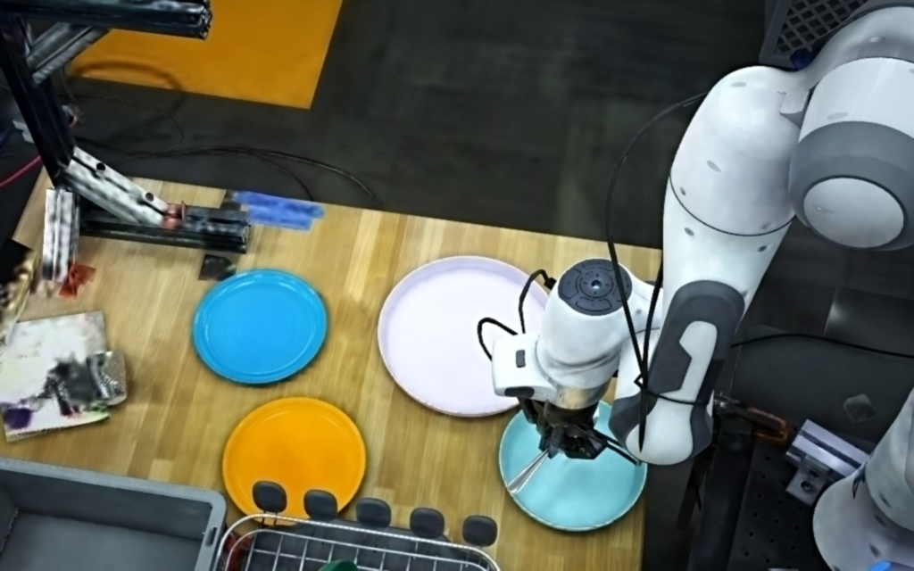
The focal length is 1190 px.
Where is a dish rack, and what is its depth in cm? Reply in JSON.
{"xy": [435, 552], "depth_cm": 141.0}
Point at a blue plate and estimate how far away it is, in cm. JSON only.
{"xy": [286, 313], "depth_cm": 160.7}
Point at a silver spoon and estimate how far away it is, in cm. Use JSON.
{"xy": [537, 461], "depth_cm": 142.5}
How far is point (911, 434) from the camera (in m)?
1.02
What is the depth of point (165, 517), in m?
1.39
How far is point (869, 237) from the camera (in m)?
0.82
